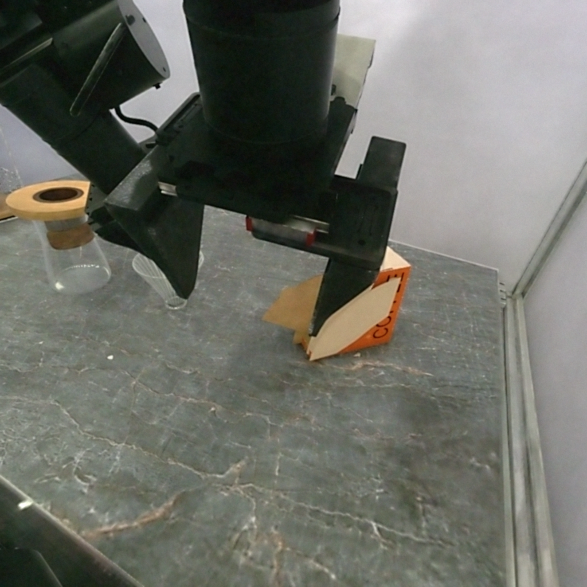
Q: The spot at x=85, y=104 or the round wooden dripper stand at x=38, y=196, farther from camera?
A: round wooden dripper stand at x=38, y=196
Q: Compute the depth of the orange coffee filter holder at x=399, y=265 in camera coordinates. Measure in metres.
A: 0.448
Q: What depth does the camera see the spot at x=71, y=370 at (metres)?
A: 0.414
